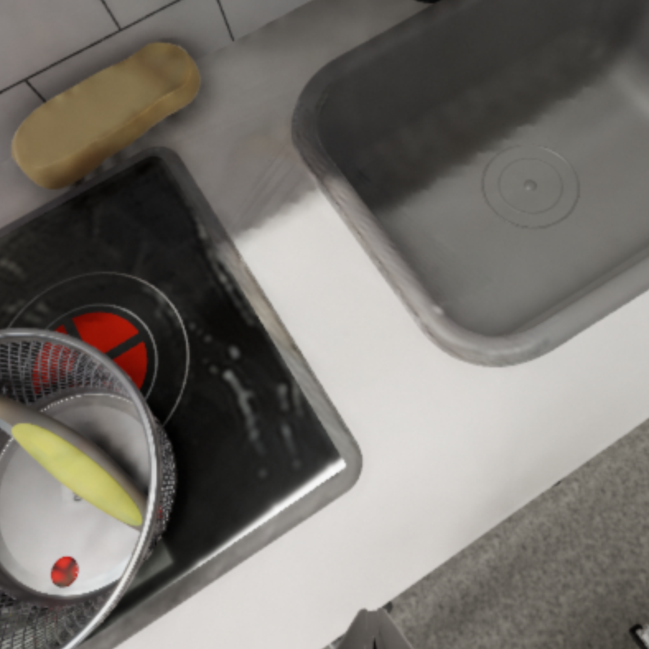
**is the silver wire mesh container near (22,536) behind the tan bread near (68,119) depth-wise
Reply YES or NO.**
NO

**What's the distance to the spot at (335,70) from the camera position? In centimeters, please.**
26.3 cm

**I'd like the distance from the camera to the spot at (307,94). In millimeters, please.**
260 mm

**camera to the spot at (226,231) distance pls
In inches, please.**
9.9 in

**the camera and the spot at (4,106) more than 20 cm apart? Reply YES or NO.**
YES

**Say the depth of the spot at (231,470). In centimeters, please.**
21.4 cm

